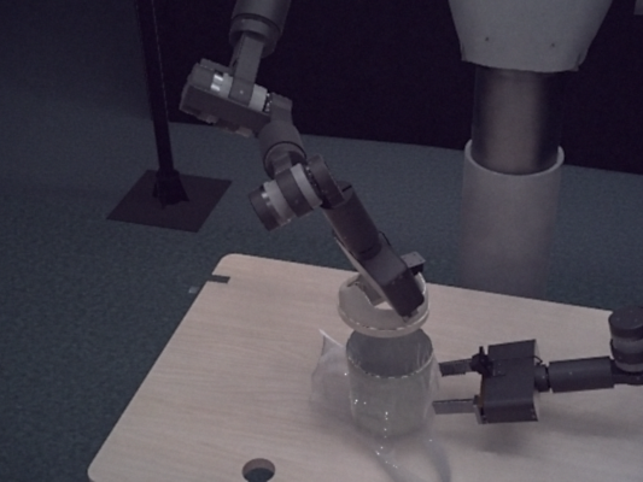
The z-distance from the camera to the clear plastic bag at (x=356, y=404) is 1.5 m.
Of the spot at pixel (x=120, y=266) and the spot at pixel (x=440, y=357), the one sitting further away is the spot at pixel (x=120, y=266).
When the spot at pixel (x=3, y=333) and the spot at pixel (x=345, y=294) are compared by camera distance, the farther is the spot at pixel (x=3, y=333).
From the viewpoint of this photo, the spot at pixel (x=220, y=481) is 1.5 m away.
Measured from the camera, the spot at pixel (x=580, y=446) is 1.5 m away.
